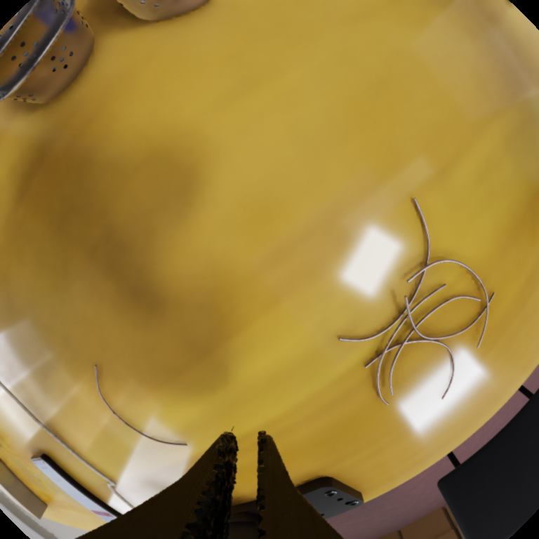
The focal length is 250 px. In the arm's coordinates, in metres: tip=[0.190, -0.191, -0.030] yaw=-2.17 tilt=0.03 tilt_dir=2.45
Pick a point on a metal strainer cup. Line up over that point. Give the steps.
Metal strainer cup: at (52, 92)
Going straight down, the gripper lands at: (253, 382)
Error right in the image ~ -0.117 m
Error up in the image ~ 0.166 m
Image right, in the arm's axes = (cos(yaw), sin(yaw)) = (cos(-2.17), sin(-2.17)) = (-0.564, -0.826)
Image up, in the arm's axes = (-sin(yaw), cos(yaw)) = (0.826, -0.564)
Move = error right * image right + error up * image up = -0.117 * (-0.564, -0.826) + 0.166 * (0.826, -0.564) = (0.203, 0.003) m
New position = tip + move = (0.190, -0.191) + (0.203, 0.003) = (0.393, -0.188) m
Length of the move = sqrt(0.203**2 + 0.003**2) = 0.203 m
Already lined up (within 0.02 m)? 0.203 >= 0.02, so no
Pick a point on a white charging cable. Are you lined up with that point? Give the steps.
White charging cable: at (50, 432)
Going straight down, the gripper lands at: (253, 382)
Error right in the image ~ -0.205 m
Error up in the image ~ -0.102 m
Image right, in the arm's axes = (cos(yaw), sin(yaw)) = (cos(-2.17), sin(-2.17)) = (-0.564, -0.826)
Image up, in the arm's axes = (-sin(yaw), cos(yaw)) = (0.826, -0.564)
Move = error right * image right + error up * image up = -0.205 * (-0.564, -0.826) + (-0.102) * (0.826, -0.564) = (0.031, 0.227) m
New position = tip + move = (0.190, -0.191) + (0.031, 0.227) = (0.221, 0.036) m
Length of the move = sqrt(0.031**2 + 0.227**2) = 0.229 m
Lined up (within 0.02 m)? 0.229 >= 0.02, so no
